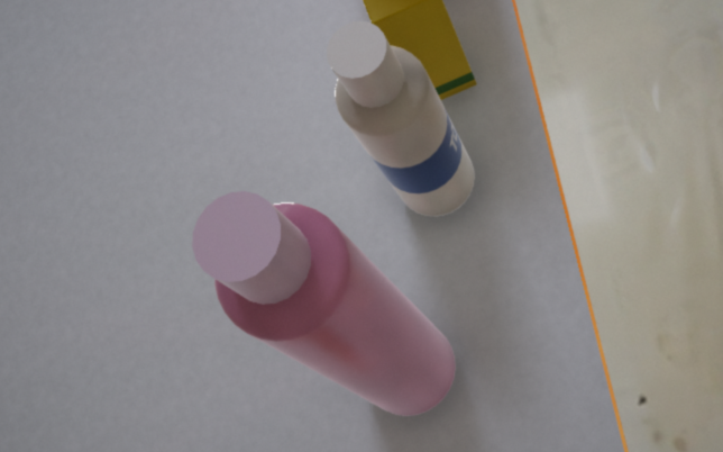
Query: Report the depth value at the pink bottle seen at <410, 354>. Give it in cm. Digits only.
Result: 30.2
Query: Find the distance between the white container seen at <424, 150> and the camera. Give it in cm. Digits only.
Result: 32.2
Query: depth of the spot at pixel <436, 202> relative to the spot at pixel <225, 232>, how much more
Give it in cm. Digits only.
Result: 13.9
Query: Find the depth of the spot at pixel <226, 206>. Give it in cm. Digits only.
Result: 22.3
